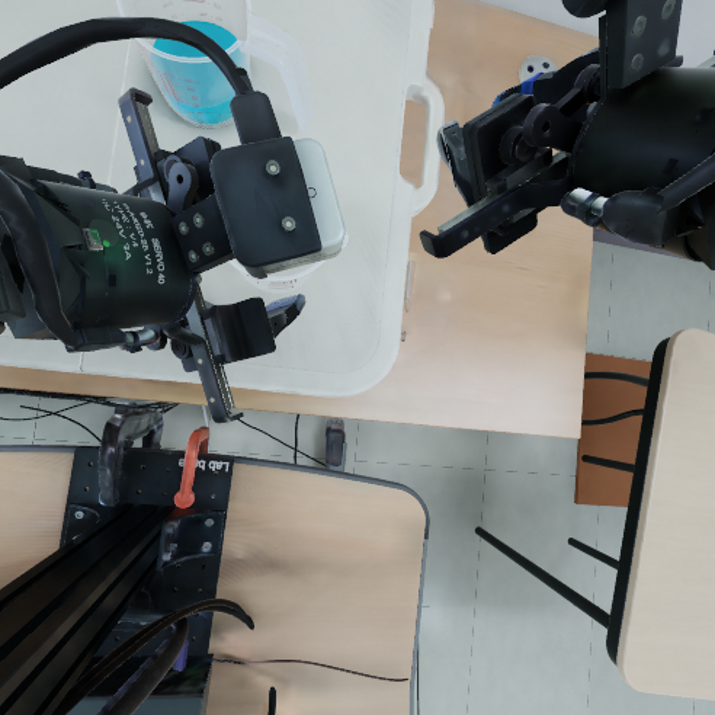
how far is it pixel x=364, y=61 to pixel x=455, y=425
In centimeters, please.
47
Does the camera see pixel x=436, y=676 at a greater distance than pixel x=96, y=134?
Yes
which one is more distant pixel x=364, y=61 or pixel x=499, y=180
pixel x=364, y=61
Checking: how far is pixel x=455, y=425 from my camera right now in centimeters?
64
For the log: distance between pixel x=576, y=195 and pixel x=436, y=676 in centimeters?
162
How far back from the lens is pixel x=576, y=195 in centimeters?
15
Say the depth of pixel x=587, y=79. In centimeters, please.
16
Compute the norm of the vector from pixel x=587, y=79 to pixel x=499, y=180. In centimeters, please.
5
